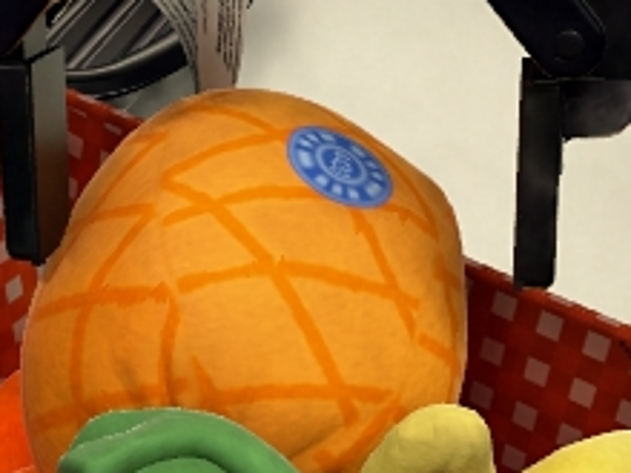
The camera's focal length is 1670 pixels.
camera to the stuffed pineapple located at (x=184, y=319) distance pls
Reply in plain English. Maybe 28 cm.
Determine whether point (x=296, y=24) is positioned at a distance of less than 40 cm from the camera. No
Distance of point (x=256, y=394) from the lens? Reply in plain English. It's about 28 cm away.
